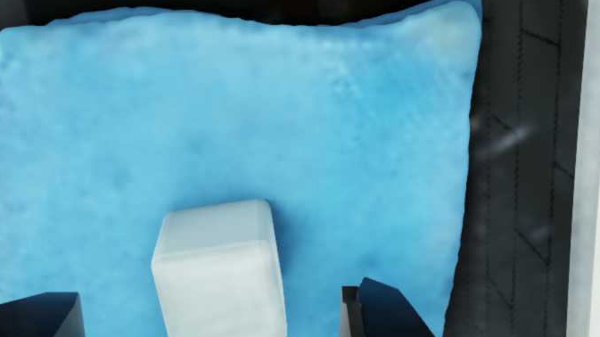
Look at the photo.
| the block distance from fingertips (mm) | 12 |
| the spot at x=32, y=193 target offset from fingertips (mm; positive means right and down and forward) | [-43, -11, +35] |
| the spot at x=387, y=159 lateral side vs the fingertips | right |
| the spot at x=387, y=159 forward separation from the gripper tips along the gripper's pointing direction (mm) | 38 |
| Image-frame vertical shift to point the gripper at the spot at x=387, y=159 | up |
